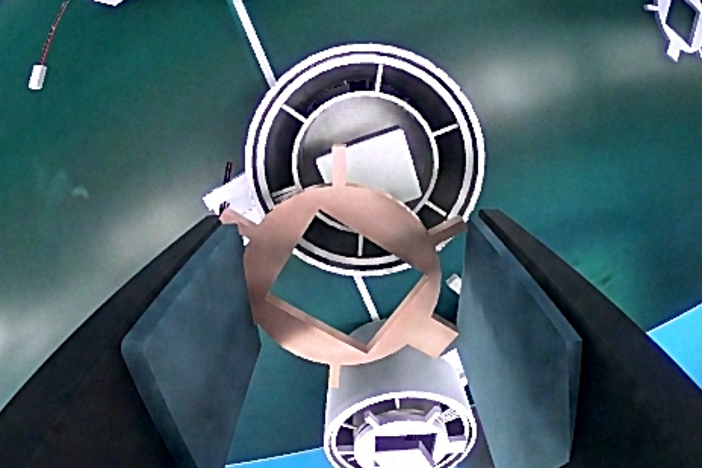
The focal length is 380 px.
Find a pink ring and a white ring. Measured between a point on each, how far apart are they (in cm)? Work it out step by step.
Pink ring: pixel (280, 321), depth ≈ 7.3 cm
White ring: pixel (670, 52), depth ≈ 11.3 cm
Offset in the image plane ≈ 19.4 cm
Depth offset = 11.3 − 7.3 = 4.0 cm
Straight-line distance = √(offset in the image plane² + depth offset²) = √(19.4² + 4.0²) = 19.8 cm
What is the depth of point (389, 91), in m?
0.114
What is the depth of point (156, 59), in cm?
11.8
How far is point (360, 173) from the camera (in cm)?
8.7
